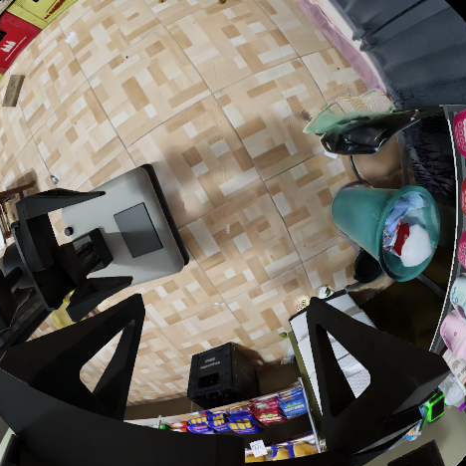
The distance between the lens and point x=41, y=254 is 16 cm.
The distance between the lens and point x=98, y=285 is 23 cm.
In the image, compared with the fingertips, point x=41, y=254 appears higher.
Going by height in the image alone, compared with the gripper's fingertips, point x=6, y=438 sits lower.
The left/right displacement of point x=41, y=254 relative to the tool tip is 18 cm left.
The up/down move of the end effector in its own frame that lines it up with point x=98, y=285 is 7 cm down.
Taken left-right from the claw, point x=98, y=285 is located 15 cm left.
